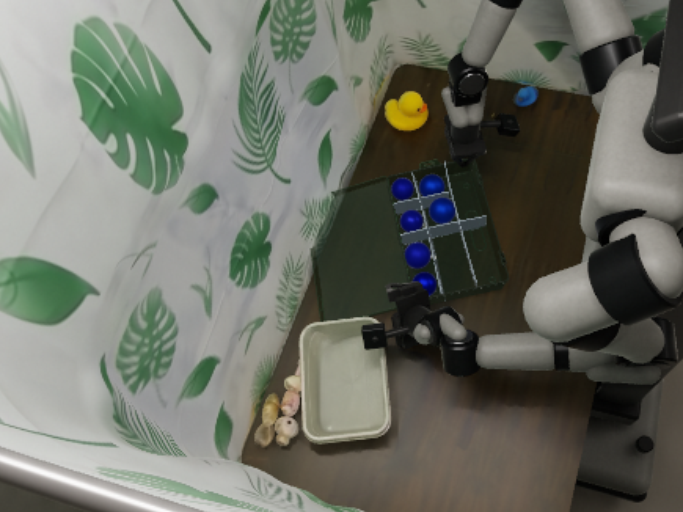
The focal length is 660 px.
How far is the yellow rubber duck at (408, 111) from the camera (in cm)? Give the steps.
Physical size ~ 9.1 cm
Edges: (389, 121), (425, 103)
Apparent size = sqrt((425 - 389)**2 + (121 - 103)**2) = 40 px
Distance from the camera = focal length * physical size / apparent size = 660 * 9.1 / 40 = 150.2 cm
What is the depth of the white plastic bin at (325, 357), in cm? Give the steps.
Physical size ~ 22.8 cm
Edges: (337, 320), (348, 441)
Apparent size = sqrt((348 - 337)**2 + (441 - 320)**2) = 121 px
Distance from the camera = focal length * physical size / apparent size = 660 * 22.8 / 121 = 124.4 cm
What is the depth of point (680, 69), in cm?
62.5
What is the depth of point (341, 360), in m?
1.309
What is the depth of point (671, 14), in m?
0.672
